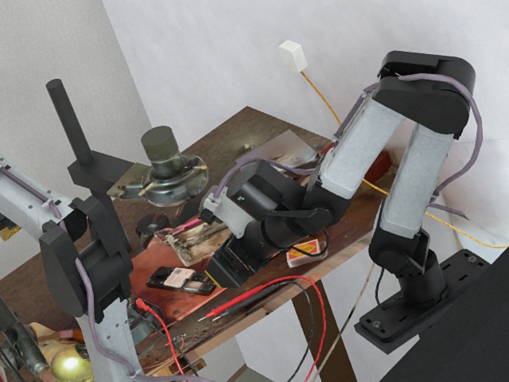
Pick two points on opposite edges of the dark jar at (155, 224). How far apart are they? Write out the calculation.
True span ≈ 5.8 cm
Edges: (138, 237), (168, 216)
Span in the image = √((168 - 138)² + (237 - 216)²) = 37 px
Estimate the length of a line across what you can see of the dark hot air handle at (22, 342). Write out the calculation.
True span ≈ 3.1 cm
Edges: (14, 349), (31, 337)
Span in the image = √((31 - 14)² + (349 - 337)²) = 21 px
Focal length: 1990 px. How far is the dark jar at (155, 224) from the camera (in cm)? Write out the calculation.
Depth = focal length · true span / span in the image = 1990 · 5.8 / 37 = 311.9 cm
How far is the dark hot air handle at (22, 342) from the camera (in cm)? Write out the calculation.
Depth = focal length · true span / span in the image = 1990 · 3.1 / 21 = 293.8 cm
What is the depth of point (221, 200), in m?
2.842
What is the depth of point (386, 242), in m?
2.767
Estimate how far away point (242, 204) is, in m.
2.779
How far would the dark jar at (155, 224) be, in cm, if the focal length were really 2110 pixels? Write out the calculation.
Depth = focal length · true span / span in the image = 2110 · 5.8 / 37 = 330.8 cm
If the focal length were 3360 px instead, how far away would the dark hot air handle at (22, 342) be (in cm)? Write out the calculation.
Depth = focal length · true span / span in the image = 3360 · 3.1 / 21 = 496.0 cm
